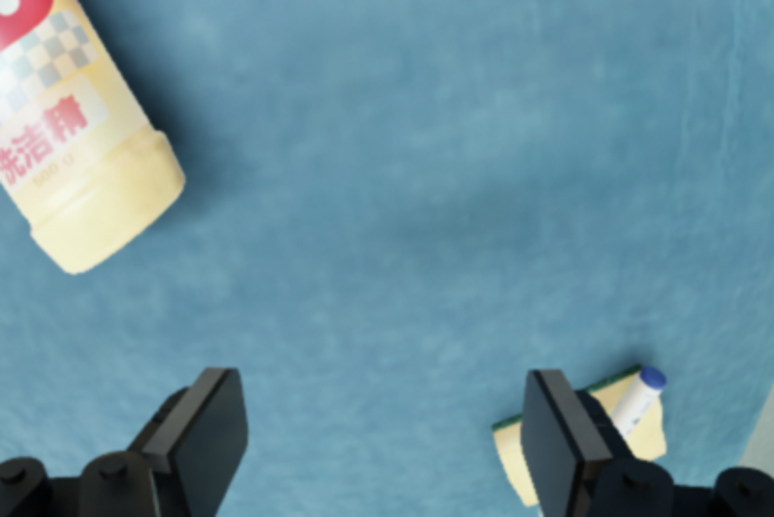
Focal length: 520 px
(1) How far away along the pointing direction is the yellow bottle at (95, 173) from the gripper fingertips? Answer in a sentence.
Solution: The yellow bottle is 39 mm ahead.
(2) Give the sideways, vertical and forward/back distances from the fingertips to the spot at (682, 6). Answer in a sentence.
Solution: The move is 117 mm right, 117 mm up and 92 mm forward.
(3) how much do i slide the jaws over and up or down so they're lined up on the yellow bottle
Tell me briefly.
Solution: 90 mm left and 53 mm up, roughly.
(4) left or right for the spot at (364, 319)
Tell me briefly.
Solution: Left!
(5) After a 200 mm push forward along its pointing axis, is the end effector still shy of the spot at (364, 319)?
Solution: No
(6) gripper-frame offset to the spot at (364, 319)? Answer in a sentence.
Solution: Using the gripper's own axes, the move from the fingertips to the spot at (364, 319) is 14 mm left, 25 mm down and 121 mm forward.
